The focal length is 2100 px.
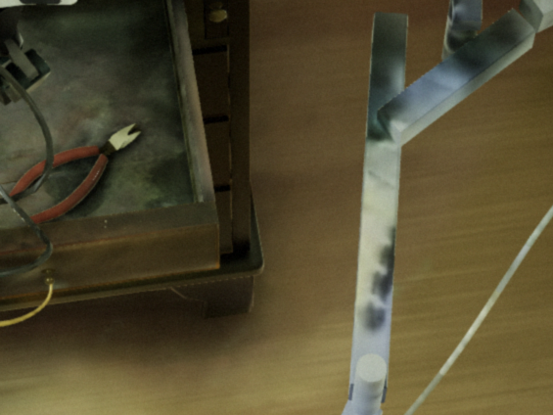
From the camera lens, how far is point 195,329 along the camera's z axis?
2489mm

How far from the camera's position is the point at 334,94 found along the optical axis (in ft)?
8.59

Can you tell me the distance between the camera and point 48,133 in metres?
1.48

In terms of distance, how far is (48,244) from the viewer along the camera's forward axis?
56.61 inches

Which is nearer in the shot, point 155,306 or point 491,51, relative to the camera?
point 491,51

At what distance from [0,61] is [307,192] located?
98.9 centimetres

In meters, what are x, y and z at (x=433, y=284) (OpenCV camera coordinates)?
(0.187, 0.092, 2.517)

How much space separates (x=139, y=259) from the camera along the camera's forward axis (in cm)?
174.9

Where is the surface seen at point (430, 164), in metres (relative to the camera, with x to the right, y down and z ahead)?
(0.188, -0.052, 2.581)

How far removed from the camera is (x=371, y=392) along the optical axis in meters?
1.12

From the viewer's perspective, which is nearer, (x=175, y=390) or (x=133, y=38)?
(x=133, y=38)

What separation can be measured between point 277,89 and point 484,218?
305mm

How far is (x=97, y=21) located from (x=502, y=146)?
851mm

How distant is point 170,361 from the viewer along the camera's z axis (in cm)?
247.2

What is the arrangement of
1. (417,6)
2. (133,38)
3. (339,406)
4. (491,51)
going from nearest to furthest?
(491,51), (133,38), (339,406), (417,6)

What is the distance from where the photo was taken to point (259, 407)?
8.039ft

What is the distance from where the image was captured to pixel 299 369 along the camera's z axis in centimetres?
247.0

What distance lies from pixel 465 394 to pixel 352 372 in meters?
1.34

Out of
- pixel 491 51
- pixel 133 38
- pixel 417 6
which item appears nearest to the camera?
pixel 491 51

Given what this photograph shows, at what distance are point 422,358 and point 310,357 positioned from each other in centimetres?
13.1

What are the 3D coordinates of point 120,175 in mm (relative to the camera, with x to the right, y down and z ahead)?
(-134, -28, 1809)

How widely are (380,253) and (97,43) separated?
741 mm

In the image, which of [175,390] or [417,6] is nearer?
[175,390]
